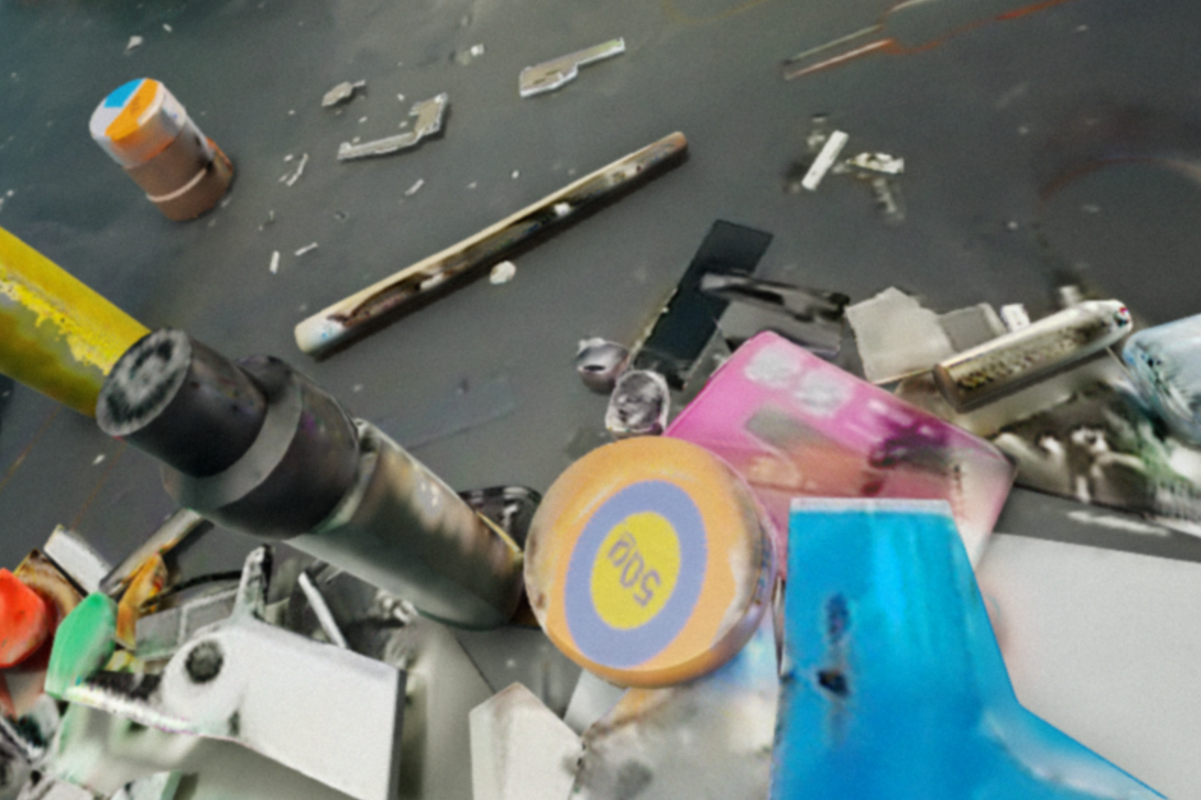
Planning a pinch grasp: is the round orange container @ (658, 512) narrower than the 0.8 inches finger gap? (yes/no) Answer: no
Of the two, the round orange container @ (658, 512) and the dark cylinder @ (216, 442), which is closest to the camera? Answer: the dark cylinder
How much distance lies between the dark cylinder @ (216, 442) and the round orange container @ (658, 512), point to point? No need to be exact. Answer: 3 inches
